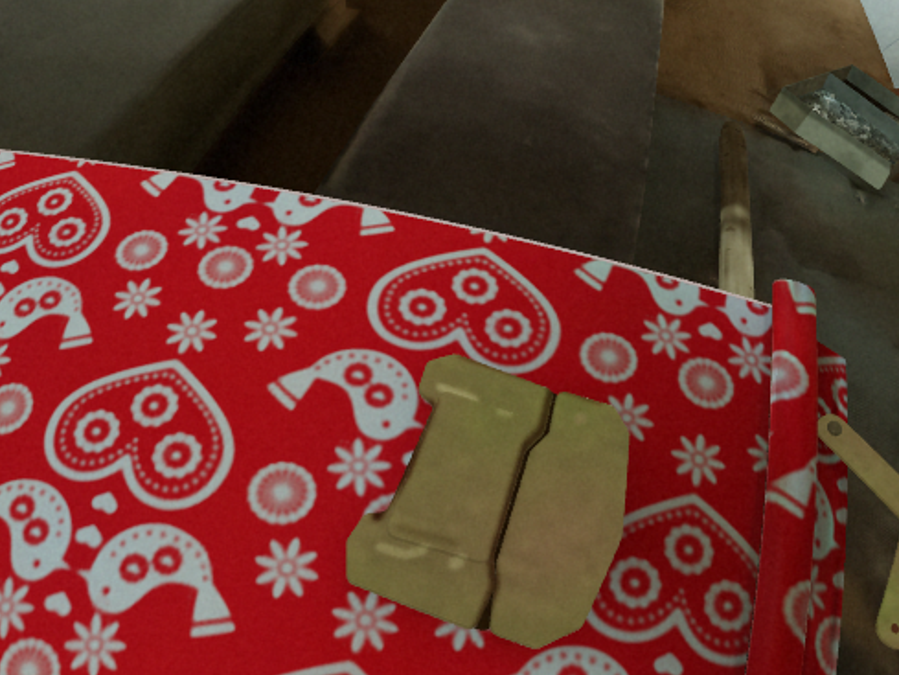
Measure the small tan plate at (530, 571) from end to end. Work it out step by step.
Real size: about 6.4 cm
Endpoints: (406, 466), (617, 547)
Apparent size = sqrt((617 - 406)^2 + (547 - 466)^2) = 226 px
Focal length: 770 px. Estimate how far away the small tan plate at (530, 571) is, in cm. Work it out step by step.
Distance from the camera = focal length * real size / apparent size = 770 * 6.4 / 226 = 21.8 cm
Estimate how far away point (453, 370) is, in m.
0.236
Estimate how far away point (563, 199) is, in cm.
28.7
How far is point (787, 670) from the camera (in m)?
0.181
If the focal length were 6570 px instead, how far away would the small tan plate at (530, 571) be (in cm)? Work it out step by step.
Distance from the camera = focal length * real size / apparent size = 6570 * 6.4 / 226 = 186.1 cm
